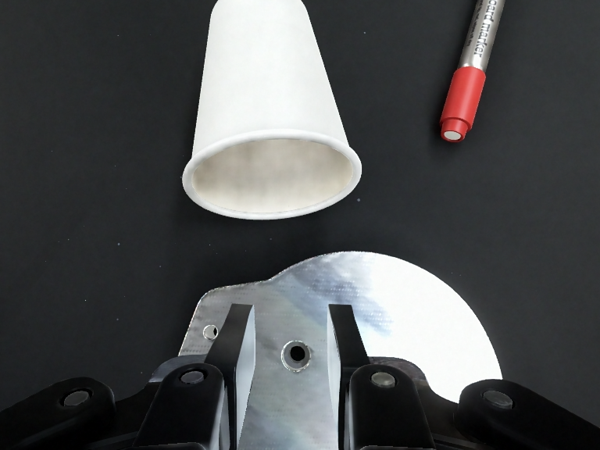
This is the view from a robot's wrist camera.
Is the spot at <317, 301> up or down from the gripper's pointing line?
down

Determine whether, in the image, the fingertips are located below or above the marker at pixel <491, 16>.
below

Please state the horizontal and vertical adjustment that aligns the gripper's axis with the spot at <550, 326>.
right: 0.142 m, then down: 0.042 m

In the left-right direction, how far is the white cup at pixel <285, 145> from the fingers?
left: 0.006 m

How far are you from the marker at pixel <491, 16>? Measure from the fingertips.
0.243 m

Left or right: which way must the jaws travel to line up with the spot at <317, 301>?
right

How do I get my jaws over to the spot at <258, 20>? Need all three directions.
left: 0.018 m, then up: 0.117 m, then forward: 0.100 m

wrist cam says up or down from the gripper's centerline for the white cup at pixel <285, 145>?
up

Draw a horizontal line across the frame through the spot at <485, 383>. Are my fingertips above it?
yes

